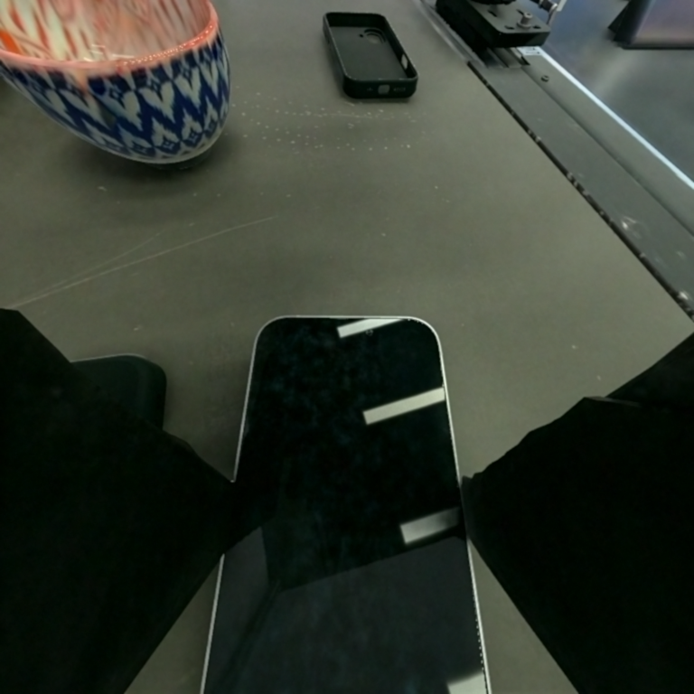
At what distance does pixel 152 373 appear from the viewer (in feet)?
0.319

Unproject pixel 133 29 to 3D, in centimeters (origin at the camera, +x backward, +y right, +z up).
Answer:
(-14.4, -14.6, 21.7)

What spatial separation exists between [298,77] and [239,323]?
0.914 ft

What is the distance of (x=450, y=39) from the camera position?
0.890ft

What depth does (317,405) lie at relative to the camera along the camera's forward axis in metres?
0.072

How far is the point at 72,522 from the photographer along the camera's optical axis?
27 mm

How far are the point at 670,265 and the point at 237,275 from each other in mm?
319

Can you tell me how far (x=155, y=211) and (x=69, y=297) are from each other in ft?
0.240

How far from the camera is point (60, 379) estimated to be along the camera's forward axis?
0.026 meters

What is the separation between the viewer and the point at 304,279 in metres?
0.134

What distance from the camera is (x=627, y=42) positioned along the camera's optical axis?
0.996 ft

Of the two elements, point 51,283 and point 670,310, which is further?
point 670,310

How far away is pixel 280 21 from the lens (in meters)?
0.254

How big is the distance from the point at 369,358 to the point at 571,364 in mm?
138

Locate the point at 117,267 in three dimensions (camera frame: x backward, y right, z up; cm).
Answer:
(-12.6, -13.7, 4.8)

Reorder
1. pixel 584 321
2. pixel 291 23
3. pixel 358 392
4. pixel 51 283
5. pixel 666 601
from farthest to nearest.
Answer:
pixel 291 23, pixel 584 321, pixel 51 283, pixel 358 392, pixel 666 601

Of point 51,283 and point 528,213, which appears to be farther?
point 528,213

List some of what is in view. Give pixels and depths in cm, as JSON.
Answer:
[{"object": "black phone case", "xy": [341, 29], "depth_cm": 25.0}]
